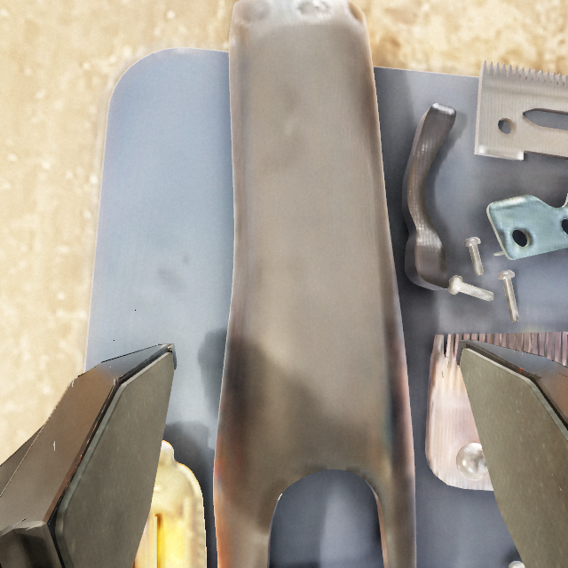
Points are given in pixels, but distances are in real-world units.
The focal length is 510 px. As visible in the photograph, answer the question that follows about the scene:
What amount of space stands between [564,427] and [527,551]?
23 mm

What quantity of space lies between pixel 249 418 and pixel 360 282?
0.113 feet

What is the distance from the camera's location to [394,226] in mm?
123

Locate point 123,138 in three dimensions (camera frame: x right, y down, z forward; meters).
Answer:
(-0.037, -0.034, 0.119)

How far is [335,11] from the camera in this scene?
0.358 ft

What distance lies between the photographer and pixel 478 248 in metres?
0.125

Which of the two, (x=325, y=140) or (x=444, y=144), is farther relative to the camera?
(x=444, y=144)

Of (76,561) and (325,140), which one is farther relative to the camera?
(325,140)

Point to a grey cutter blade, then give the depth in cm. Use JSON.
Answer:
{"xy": [493, 87], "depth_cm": 12.4}

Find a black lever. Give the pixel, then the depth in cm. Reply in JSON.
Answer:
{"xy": [421, 260], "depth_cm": 11.4}

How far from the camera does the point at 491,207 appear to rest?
11.9cm

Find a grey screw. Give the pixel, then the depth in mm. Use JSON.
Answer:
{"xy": [508, 287], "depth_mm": 121}

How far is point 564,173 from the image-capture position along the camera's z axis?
128mm

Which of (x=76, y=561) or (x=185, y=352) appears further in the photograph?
(x=185, y=352)

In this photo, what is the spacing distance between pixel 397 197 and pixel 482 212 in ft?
0.071

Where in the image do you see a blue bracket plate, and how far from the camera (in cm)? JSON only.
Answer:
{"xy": [528, 212], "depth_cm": 11.9}

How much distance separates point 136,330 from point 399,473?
6.4 cm

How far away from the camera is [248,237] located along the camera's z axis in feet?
0.345

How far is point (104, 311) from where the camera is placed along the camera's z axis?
0.381 feet

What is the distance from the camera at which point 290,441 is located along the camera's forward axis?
97mm

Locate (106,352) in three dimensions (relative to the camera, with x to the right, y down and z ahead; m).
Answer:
(-0.040, 0.016, 0.116)
